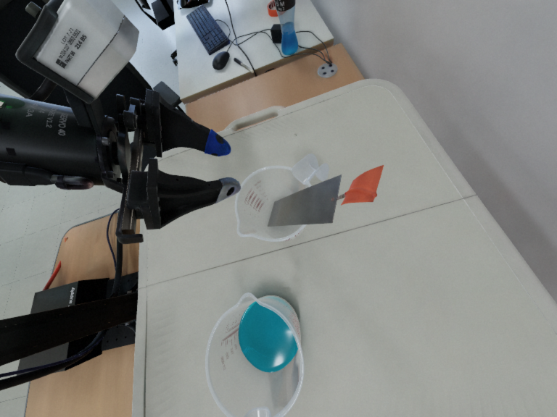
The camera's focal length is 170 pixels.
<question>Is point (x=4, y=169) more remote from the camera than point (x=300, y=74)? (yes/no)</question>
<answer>No</answer>
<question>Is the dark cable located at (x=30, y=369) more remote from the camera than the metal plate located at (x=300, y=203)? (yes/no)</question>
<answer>Yes</answer>
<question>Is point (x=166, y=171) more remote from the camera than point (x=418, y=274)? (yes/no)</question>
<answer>Yes</answer>
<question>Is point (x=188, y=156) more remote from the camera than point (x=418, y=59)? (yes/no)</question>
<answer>No</answer>
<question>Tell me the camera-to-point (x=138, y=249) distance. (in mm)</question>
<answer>554</answer>
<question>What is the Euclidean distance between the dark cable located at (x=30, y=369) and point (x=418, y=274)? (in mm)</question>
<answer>673</answer>
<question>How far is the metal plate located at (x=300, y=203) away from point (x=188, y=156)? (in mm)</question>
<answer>288</answer>
